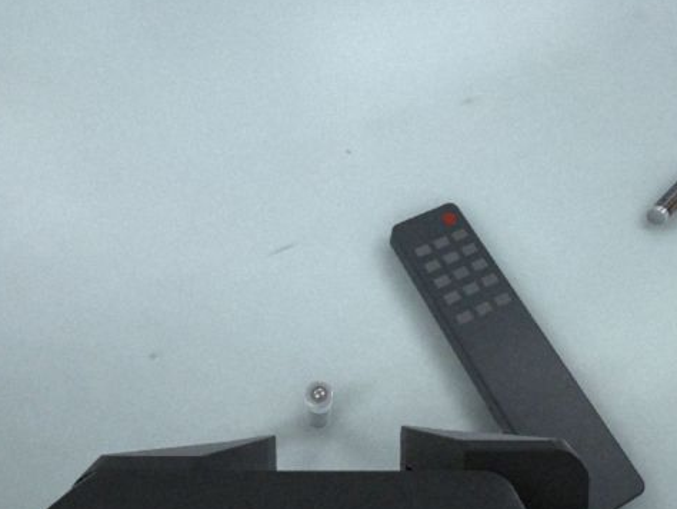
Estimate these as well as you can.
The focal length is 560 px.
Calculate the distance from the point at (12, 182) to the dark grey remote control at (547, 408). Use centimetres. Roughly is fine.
28 cm
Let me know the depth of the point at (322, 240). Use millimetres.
286 mm
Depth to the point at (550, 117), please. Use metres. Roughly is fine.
0.33 m
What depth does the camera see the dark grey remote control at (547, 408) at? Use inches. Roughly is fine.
9 in
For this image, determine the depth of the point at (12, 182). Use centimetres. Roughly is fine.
29 cm
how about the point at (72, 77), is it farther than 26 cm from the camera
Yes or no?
Yes
